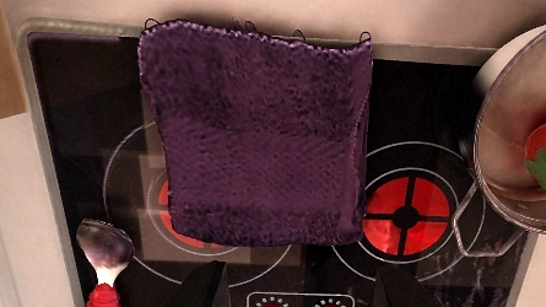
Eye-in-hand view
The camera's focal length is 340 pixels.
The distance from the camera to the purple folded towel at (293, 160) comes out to 16.9 cm.
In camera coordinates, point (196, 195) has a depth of 18.2 cm.
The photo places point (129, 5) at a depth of 16.9 cm.
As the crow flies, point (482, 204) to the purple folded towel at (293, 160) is 11.2 cm.
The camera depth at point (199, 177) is 17.8 cm.
